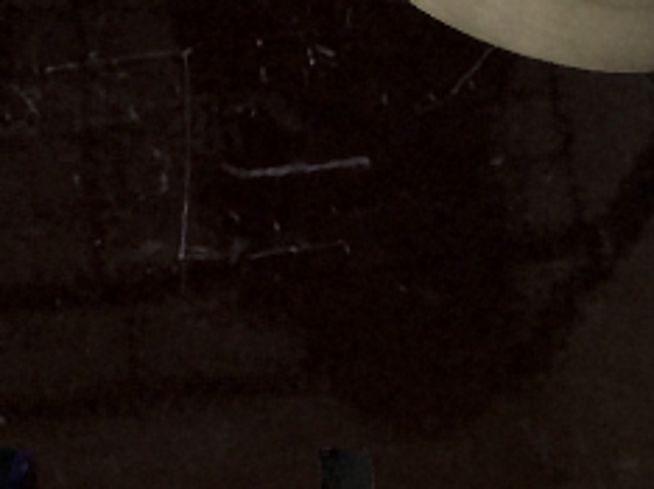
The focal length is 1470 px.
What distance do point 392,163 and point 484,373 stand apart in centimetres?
6.8

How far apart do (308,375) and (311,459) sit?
2.4 centimetres

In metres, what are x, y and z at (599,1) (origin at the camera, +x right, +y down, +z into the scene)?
(0.047, -0.042, 0.256)

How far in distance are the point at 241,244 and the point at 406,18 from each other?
8.9 centimetres

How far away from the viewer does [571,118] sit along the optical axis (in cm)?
44.5

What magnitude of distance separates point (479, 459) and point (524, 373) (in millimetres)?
28

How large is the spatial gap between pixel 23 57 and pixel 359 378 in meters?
0.14

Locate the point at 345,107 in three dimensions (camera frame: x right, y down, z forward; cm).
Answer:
(0.5, -4.1, 44.2)

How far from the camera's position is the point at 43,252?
0.42 m

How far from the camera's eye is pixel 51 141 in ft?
1.43

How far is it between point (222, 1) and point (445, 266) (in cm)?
10.8

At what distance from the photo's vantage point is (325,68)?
446 mm

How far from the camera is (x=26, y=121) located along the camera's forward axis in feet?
1.43

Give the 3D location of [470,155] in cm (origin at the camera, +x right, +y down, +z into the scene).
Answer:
(4.3, -2.7, 43.9)

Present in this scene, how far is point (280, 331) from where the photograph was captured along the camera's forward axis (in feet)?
1.37

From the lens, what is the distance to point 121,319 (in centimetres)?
41.7

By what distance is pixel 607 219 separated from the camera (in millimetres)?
435

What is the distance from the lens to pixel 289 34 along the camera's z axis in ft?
1.47
